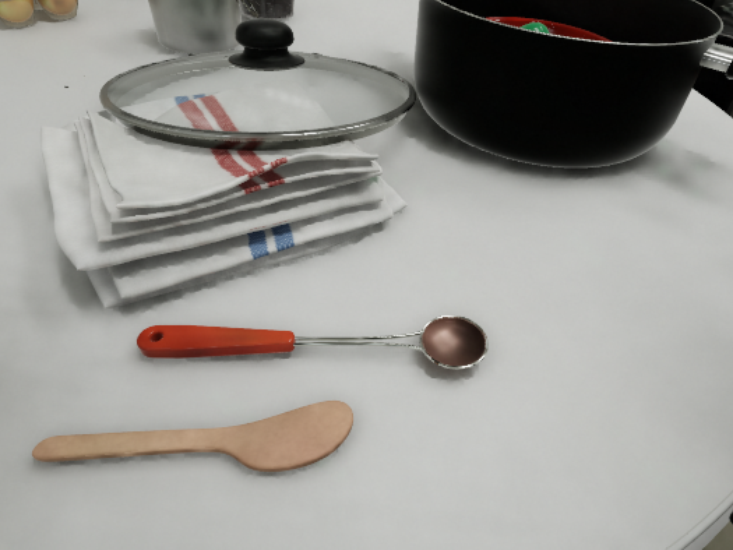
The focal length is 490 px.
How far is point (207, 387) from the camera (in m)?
0.226
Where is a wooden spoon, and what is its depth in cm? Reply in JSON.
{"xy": [314, 423], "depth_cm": 21.1}
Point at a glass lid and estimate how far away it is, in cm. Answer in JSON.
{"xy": [208, 115], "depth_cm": 32.3}
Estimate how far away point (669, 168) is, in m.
0.420
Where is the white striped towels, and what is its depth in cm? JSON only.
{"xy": [106, 186], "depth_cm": 27.1}
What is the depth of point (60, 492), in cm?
18.8
